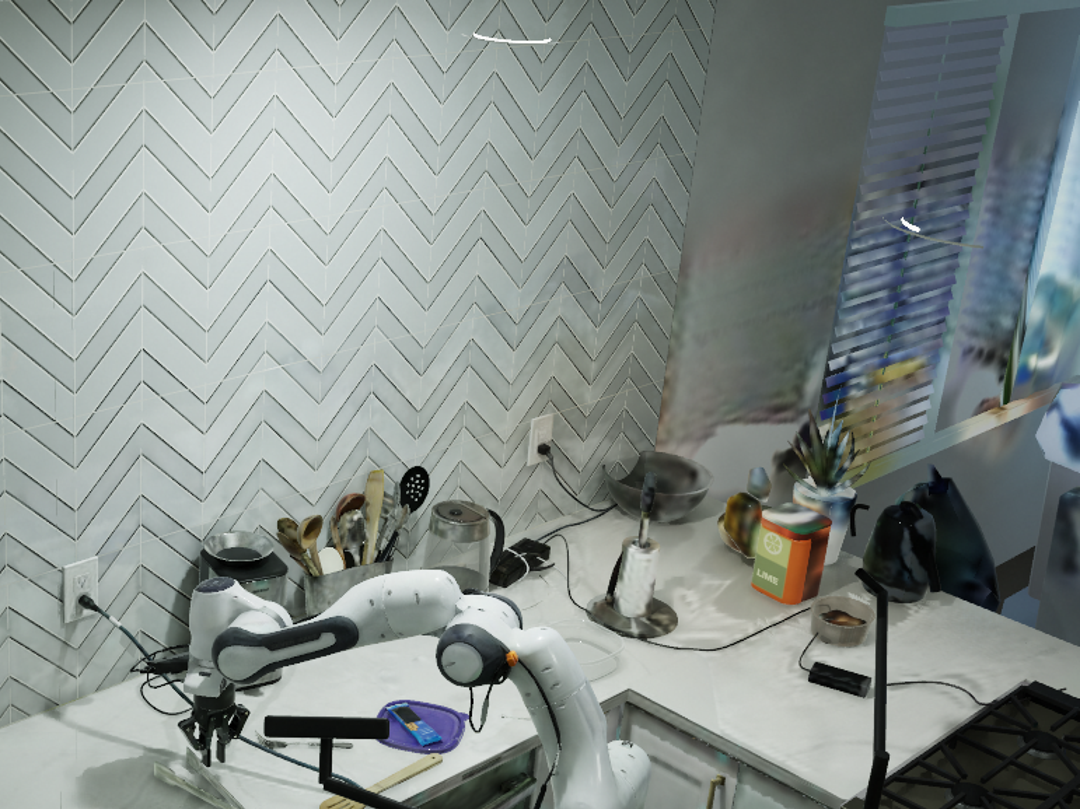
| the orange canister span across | 0.15 m |
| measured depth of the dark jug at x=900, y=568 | 3.78 m |
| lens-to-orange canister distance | 3.73 m |
